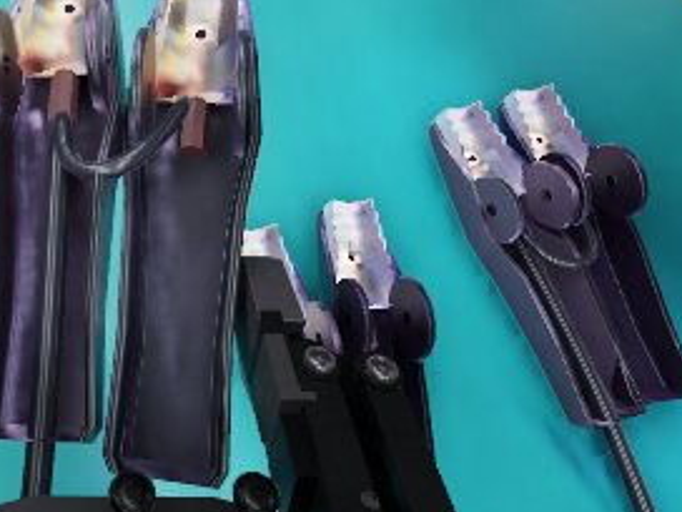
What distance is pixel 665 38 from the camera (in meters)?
0.35

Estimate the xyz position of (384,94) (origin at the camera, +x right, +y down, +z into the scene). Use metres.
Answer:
(0.015, -0.069, 0.302)

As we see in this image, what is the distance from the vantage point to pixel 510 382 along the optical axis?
0.28m

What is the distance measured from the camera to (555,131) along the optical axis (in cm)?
30.7

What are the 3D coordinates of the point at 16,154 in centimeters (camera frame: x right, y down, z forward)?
(-7.2, -2.2, 13.8)

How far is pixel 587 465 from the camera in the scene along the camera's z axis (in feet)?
0.93

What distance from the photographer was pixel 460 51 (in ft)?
1.05

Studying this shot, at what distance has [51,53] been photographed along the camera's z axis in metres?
0.14

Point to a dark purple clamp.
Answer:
(76, 48)

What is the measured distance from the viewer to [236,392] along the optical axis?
249 millimetres

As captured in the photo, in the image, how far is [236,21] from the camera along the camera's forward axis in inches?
5.97
